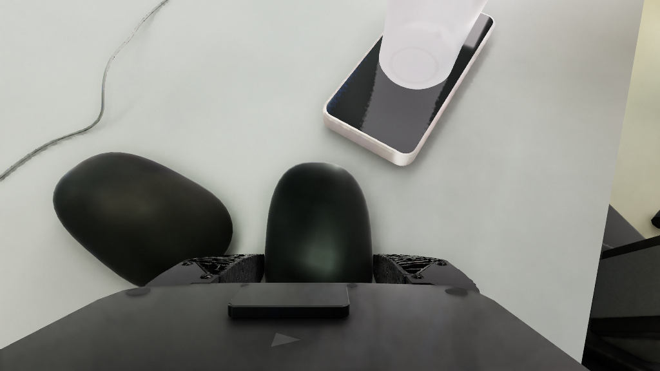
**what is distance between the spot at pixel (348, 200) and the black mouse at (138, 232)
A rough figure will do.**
12 cm

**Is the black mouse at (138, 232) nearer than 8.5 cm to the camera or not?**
nope

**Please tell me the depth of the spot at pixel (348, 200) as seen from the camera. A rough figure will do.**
18 cm

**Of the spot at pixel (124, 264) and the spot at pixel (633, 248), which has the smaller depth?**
the spot at pixel (124, 264)

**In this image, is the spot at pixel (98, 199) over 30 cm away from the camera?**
nope

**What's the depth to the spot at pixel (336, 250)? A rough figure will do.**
17 cm

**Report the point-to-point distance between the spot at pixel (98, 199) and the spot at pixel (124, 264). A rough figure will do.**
4 cm

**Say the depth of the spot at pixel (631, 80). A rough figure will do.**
121 cm

